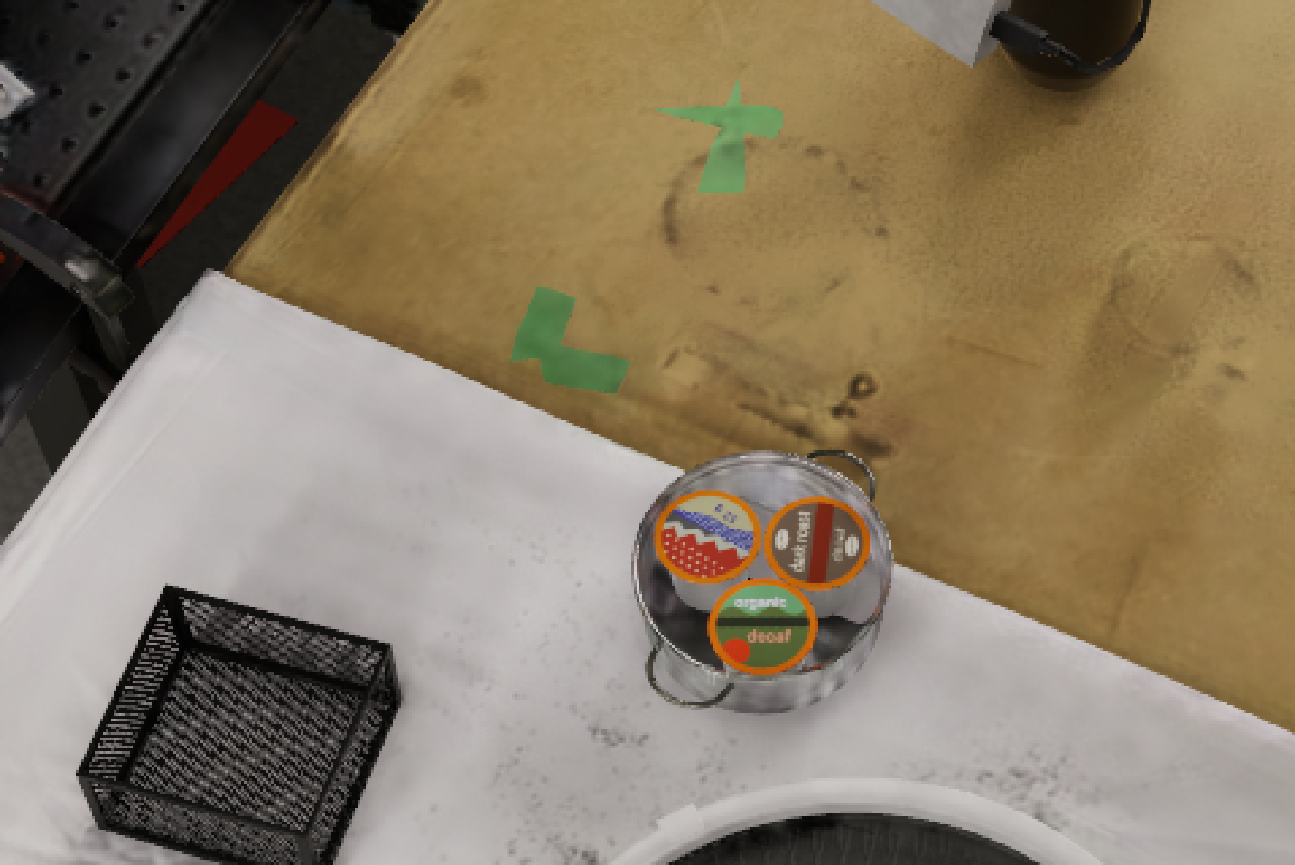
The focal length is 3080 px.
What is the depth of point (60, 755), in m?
1.422
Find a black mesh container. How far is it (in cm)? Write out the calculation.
Location: (245, 820)
Edge pixels: (111, 697), (370, 773)
Size in the image = sqrt((370 - 111)**2 + (773 - 697)**2) = 270 px
Physical size ~ 12.1 cm
Depth = focal length * physical size / size in the image = 3080 * 12.1 / 270 = 138.0 cm
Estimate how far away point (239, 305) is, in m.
1.543
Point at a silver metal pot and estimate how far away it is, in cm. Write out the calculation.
Location: (675, 641)
Edge pixels: (745, 453), (783, 712)
Size in the image = sqrt((783 - 745)**2 + (712 - 453)**2) = 262 px
Physical size ~ 12.6 cm
Depth = focal length * physical size / size in the image = 3080 * 12.6 / 262 = 148.1 cm
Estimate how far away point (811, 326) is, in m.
1.569
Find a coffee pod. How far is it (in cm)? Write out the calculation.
Location: (703, 565)
Edge pixels: (670, 574), (749, 507)
Size in the image = sqrt((749 - 670)**2 + (574 - 507)**2) = 104 px
Physical size ~ 5.0 cm
Depth = focal length * physical size / size in the image = 3080 * 5.0 / 104 = 148.1 cm
